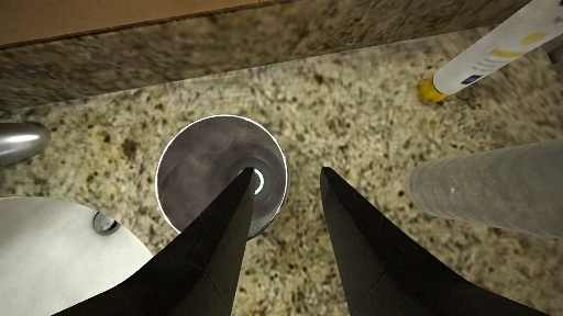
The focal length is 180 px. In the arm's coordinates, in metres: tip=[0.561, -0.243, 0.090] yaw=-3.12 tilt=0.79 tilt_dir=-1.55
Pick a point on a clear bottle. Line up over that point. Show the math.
Clear bottle: pixel (443, 187)
Going straight down, the gripper lands at: (286, 176)
Offset right in the picture ≈ 0.141 m
Offset up in the picture ≈ -0.006 m
Picture right, in the arm's axes = (cos(yaw), sin(yaw)) = (cos(-3.12), sin(-3.12)) = (-1.000, -0.022)
Picture up, in the arm's axes = (-sin(yaw), cos(yaw)) = (0.022, -1.000)
Move = offset right * picture right + offset up * picture up = 0.141 * (-1.000, -0.022) + (-0.006) * (0.022, -1.000) = (-0.141, 0.003) m
Goal = tip + move = (0.561, -0.243) + (-0.141, 0.003) = (0.420, -0.240) m
Distance to move = sqrt((-0.141)^2 + 0.003^2) = 0.141 m
Lined up before moving (within 0.02 m)? 0.141 >= 0.02, so no
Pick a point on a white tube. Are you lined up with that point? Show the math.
White tube: pixel (514, 44)
Going straight down, the gripper lands at: (286, 176)
Offset right in the picture ≈ 0.182 m
Offset up in the picture ≈ 0.107 m
Picture right, in the arm's axes = (cos(yaw), sin(yaw)) = (cos(-3.12), sin(-3.12)) = (-1.000, -0.022)
Picture up, in the arm's axes = (-sin(yaw), cos(yaw)) = (0.022, -1.000)
Move = offset right * picture right + offset up * picture up = 0.182 * (-1.000, -0.022) + 0.107 * (0.022, -1.000) = (-0.180, -0.111) m
Goal = tip + move = (0.561, -0.243) + (-0.180, -0.111) = (0.381, -0.354) m
Distance to move = sqrt((-0.180)^2 + (-0.111)^2) = 0.211 m
Lined up (within 0.02 m)? 0.211 >= 0.02, so no
